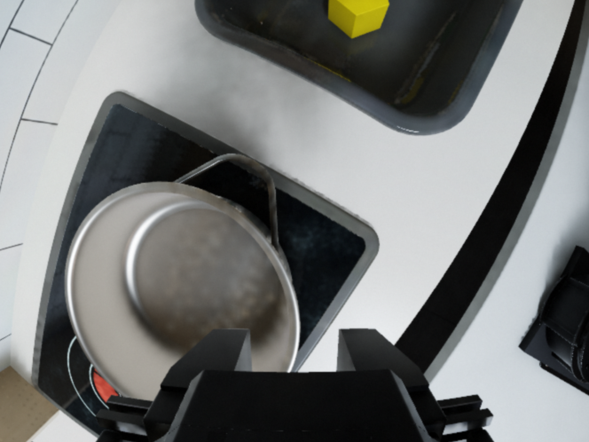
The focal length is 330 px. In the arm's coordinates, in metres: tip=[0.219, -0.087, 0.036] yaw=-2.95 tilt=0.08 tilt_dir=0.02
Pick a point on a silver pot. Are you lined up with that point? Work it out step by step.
Silver pot: at (206, 248)
Going straight down, the gripper lands at: (298, 326)
Offset right in the image ≈ -0.056 m
Offset up in the image ≈ 0.021 m
Image right, in the arm's axes = (cos(yaw), sin(yaw)) = (cos(-2.95), sin(-2.95)) = (-0.982, -0.190)
Image up, in the arm's axes = (-sin(yaw), cos(yaw)) = (0.190, -0.982)
Move = offset right * image right + offset up * image up = -0.056 * (-0.982, -0.190) + 0.021 * (0.190, -0.982) = (0.059, -0.010) m
Target = tip + move = (0.219, -0.087) + (0.059, -0.010) = (0.278, -0.097) m
Length of the move = sqrt(0.059^2 + (-0.010)^2) = 0.060 m
Lined up (within 0.02 m)? 0.060 >= 0.02, so no
